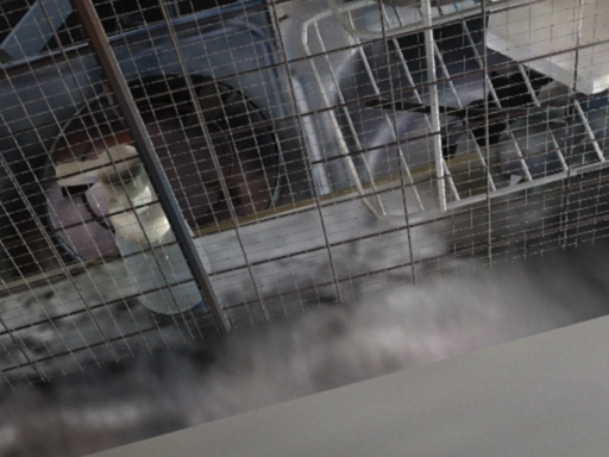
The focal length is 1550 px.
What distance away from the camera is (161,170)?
0.90 meters

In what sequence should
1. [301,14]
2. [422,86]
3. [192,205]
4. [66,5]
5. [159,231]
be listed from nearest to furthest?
1. [422,86]
2. [159,231]
3. [192,205]
4. [301,14]
5. [66,5]

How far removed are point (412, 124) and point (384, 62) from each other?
3.97 inches

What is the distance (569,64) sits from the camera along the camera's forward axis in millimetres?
1057

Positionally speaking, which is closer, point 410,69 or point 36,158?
point 36,158

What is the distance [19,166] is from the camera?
1.49 m

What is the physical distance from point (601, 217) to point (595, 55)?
114mm

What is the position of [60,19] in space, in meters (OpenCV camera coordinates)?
(-0.358, -0.306, 2.264)

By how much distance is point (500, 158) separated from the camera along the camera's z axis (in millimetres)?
1133

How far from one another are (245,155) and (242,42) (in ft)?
0.45

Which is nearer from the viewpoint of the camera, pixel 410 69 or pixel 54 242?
pixel 54 242

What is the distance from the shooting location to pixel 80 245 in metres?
1.42

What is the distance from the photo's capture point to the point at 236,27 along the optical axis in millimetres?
1539

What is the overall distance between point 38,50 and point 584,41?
4.324 feet

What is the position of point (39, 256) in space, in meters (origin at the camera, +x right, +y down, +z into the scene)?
(-0.247, 0.026, 1.439)

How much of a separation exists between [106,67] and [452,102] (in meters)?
1.00

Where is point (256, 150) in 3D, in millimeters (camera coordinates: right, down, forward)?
(-45, -73, 1454)

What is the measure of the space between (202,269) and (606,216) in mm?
288

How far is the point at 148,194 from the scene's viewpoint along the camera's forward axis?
3.351 ft

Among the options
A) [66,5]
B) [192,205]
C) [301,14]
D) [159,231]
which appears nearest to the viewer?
[159,231]

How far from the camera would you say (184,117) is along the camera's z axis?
148.7 centimetres

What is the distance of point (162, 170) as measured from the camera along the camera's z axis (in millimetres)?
907

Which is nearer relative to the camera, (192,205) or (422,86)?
(422,86)
